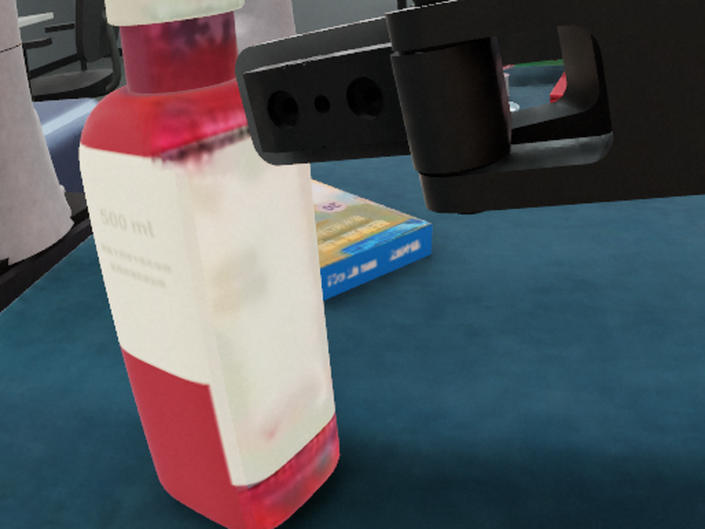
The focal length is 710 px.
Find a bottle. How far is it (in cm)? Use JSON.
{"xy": [190, 208], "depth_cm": 17.8}
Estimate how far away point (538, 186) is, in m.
0.078
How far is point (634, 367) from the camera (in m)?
0.309
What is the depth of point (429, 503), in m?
0.240
